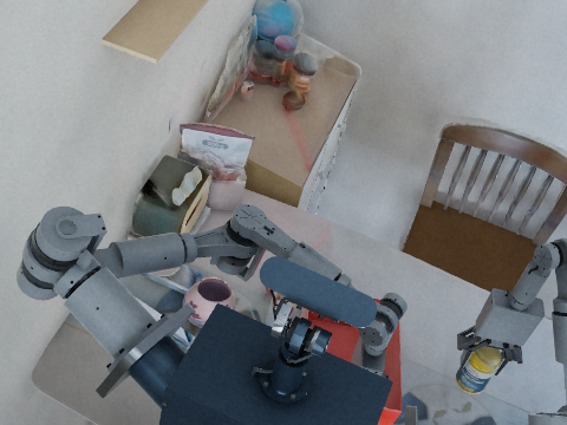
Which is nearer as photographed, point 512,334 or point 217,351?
point 217,351

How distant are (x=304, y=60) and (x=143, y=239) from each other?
3.917 feet

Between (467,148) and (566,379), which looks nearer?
(566,379)

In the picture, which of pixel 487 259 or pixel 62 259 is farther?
pixel 487 259

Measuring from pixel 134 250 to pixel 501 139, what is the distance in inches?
59.28

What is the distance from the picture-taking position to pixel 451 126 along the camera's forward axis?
101.14 inches

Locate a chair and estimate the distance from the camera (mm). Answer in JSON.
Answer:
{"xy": [494, 259], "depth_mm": 2630}

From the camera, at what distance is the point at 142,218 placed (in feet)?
6.421

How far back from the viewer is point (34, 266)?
1.244 m

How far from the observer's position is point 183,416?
3.782ft

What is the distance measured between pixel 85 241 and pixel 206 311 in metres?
0.642

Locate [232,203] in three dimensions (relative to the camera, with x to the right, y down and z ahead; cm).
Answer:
(-12.7, -2.2, 214.3)

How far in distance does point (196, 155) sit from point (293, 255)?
657 millimetres

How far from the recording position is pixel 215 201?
83.99 inches

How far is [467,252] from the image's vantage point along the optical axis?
2.629 metres

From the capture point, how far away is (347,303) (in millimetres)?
1062

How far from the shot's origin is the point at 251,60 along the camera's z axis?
2492 mm

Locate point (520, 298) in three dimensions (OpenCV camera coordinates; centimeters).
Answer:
(41.9, 15.1, 151.8)
